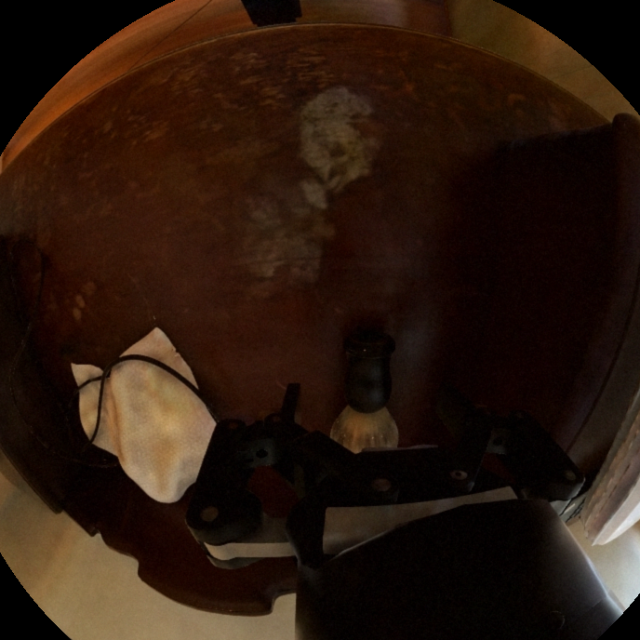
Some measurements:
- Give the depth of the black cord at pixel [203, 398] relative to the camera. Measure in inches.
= 7.6
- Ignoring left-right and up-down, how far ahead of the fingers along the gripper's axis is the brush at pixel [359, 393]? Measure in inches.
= 0.2
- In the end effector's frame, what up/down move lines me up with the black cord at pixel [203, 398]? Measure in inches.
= down: 0.7
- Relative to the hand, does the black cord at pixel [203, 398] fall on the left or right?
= left
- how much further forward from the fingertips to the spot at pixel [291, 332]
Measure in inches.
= 1.5
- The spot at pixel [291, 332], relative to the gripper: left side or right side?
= left
